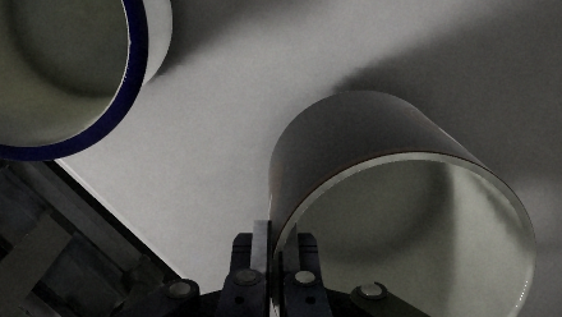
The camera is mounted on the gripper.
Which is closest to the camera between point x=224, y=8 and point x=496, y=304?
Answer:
point x=496, y=304
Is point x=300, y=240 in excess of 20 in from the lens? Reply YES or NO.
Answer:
NO.
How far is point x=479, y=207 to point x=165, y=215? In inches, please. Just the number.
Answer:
6.4
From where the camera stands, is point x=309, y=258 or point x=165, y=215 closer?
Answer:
point x=309, y=258
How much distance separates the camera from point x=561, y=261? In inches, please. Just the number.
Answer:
11.7
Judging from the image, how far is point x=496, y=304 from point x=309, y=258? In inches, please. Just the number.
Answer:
2.9
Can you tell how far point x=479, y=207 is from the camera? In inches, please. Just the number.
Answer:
8.3
